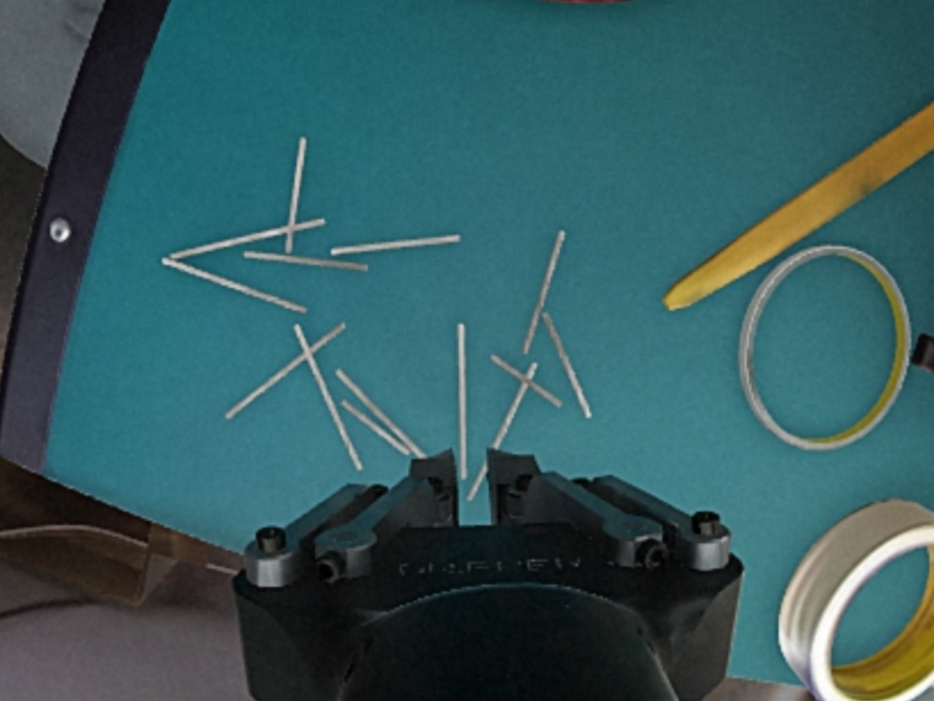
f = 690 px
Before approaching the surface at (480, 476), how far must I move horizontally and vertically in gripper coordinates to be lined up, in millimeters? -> Right 6 mm / down 15 mm.
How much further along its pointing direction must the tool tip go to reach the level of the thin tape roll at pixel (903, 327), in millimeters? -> 16 mm.
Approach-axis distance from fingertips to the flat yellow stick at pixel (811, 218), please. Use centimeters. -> 1.8 cm.
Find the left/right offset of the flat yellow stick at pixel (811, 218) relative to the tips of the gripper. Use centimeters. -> Right 13.4 cm.
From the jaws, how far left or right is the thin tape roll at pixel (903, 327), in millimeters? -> Right 182 mm.
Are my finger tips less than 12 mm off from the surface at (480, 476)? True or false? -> False.
